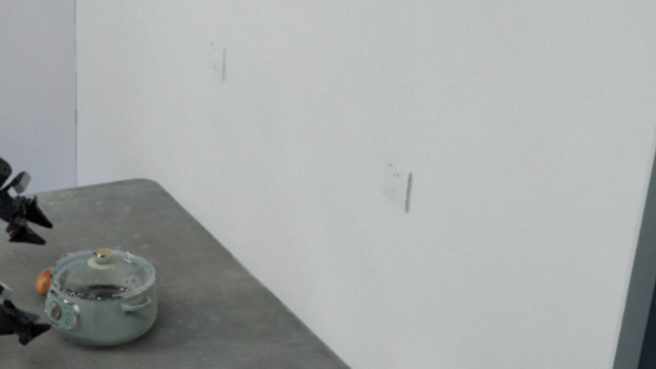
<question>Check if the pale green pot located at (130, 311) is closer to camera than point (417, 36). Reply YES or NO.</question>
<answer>NO</answer>
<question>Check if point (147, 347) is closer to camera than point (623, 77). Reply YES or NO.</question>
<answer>NO</answer>
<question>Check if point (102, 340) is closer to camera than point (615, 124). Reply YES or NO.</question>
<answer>NO</answer>
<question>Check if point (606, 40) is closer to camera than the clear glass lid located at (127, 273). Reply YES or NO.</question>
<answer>YES</answer>
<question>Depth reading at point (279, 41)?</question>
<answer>around 2.93 m</answer>
